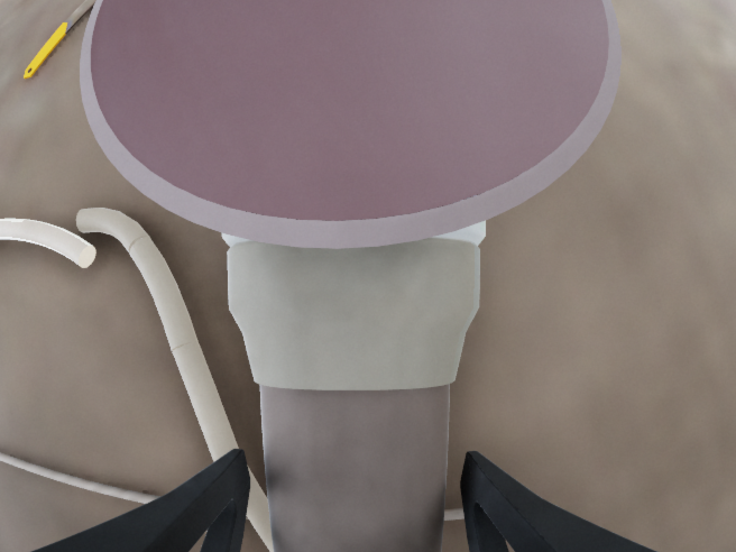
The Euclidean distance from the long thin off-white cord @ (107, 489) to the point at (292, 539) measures 0.092 m.
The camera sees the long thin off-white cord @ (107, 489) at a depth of 0.118 m.
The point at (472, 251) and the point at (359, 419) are 0.046 m apart.
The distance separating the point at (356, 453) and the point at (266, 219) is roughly 0.063 m.
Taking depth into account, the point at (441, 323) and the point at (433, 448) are 0.031 m apart.
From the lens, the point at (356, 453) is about 0.085 m away.
